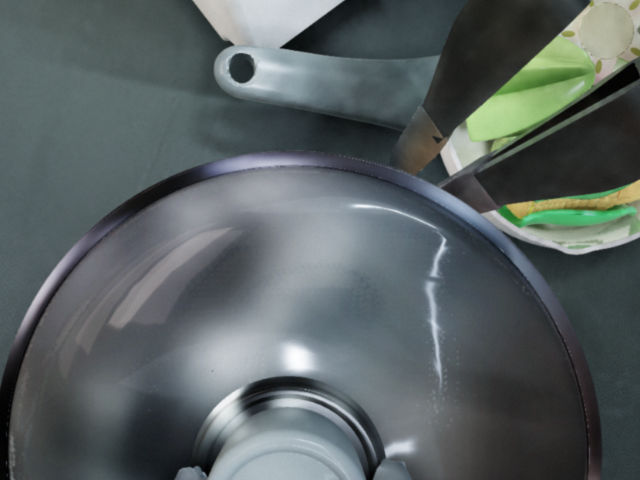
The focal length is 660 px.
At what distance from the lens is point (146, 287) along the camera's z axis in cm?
11.7

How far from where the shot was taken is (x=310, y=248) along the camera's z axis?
116mm

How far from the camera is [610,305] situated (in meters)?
0.30

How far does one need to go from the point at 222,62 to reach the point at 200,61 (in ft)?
0.14

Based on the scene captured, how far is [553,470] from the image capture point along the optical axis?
0.398 ft

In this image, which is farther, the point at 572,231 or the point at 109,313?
the point at 572,231

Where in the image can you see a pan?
(405,81)

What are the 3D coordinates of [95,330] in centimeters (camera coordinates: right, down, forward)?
(-4.0, 1.6, 11.7)

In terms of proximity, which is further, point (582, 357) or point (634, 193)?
point (634, 193)

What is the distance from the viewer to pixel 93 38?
0.27m

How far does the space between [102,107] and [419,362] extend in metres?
0.20

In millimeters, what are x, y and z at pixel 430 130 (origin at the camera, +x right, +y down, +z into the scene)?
(31, -30, 186)

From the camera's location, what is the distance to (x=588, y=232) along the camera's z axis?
28.8cm

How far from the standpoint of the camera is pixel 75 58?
27.3 cm

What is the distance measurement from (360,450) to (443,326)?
0.086 feet

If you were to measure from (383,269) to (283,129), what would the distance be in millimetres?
179

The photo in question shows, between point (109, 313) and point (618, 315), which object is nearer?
point (109, 313)

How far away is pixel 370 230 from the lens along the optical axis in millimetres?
117
